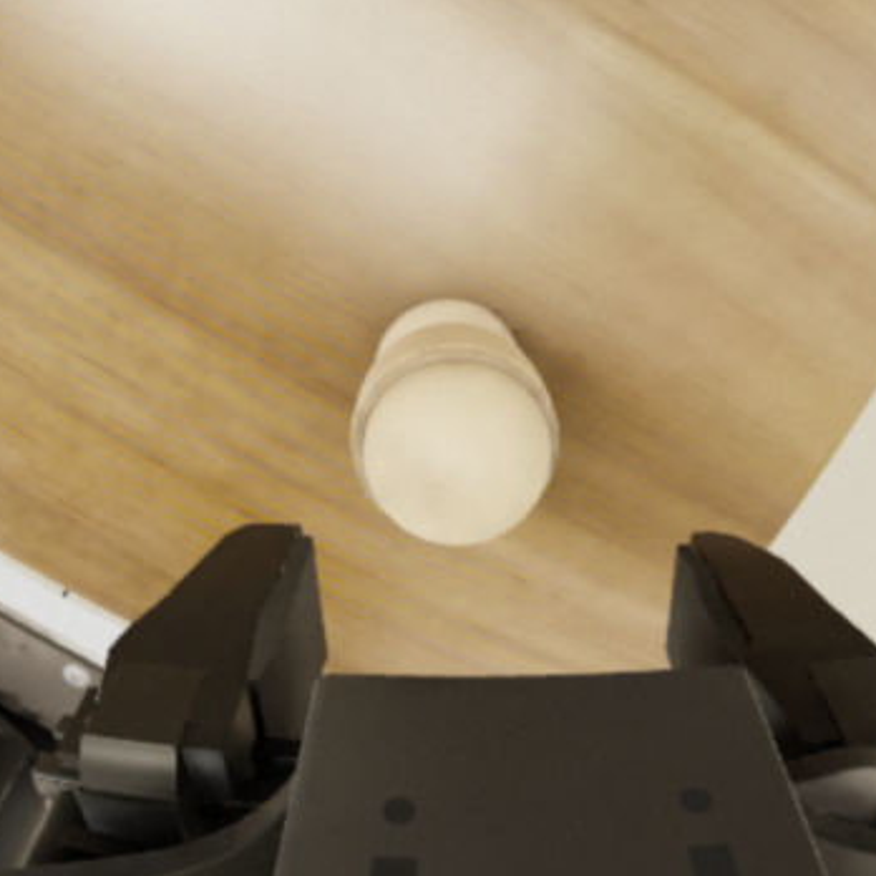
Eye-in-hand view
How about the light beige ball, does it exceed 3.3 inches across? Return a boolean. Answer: False
